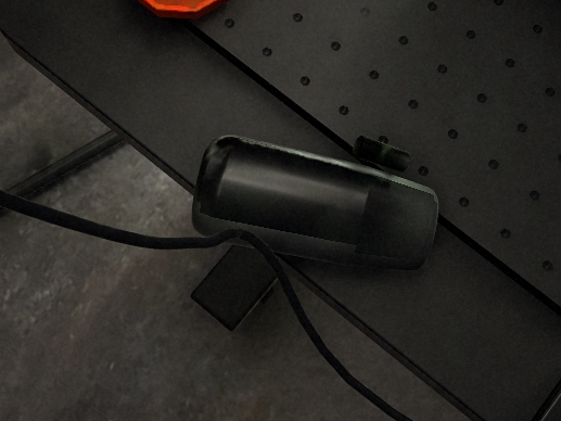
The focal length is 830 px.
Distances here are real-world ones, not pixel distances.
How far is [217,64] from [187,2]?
0.118 feet

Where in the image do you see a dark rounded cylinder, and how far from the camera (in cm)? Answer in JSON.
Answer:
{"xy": [238, 178], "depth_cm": 37.3}

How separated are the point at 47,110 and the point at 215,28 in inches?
33.28

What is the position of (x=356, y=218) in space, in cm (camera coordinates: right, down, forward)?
(3.4, 0.4, 37.3)

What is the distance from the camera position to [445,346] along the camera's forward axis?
0.407 m

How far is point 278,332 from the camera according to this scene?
1.144m

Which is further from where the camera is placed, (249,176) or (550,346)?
(550,346)

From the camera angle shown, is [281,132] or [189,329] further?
[189,329]

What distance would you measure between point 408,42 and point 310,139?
0.237ft

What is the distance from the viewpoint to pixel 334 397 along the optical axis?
44.26 inches

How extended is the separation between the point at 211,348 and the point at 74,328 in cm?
19.0

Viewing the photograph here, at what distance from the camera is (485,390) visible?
40.2 cm

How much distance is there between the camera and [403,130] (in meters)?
0.421

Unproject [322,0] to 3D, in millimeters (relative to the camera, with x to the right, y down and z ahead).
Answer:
(22, -111, 438)

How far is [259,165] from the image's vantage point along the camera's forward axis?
376mm

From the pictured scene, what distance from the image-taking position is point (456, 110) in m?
0.424

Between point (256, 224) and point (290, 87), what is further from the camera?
point (290, 87)

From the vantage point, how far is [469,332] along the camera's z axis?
0.409m
